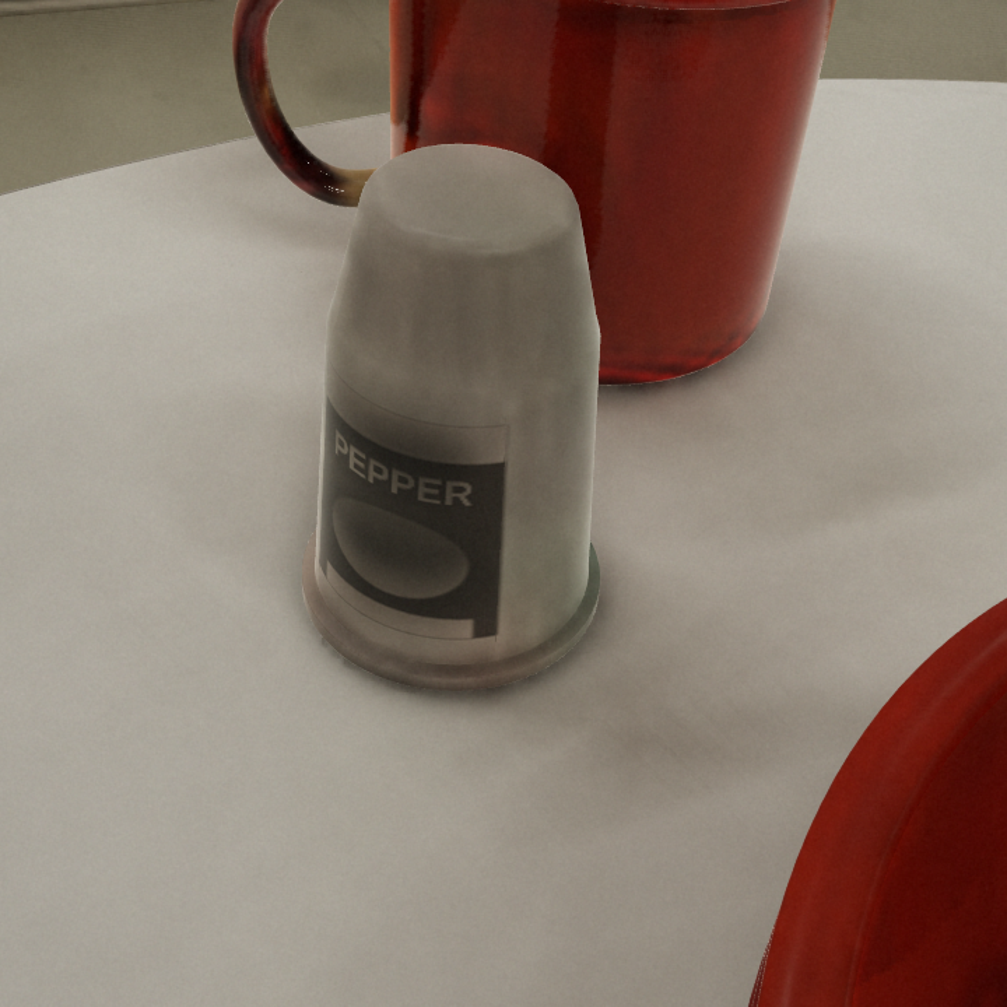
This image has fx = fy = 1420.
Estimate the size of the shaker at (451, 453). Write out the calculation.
True size: about 7.8 cm
Opposite edges: (451, 144), (451, 690)
Size in the image = 690 - 144 = 546 px
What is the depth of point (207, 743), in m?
0.199
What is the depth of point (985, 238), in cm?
33.3
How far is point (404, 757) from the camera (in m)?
0.202
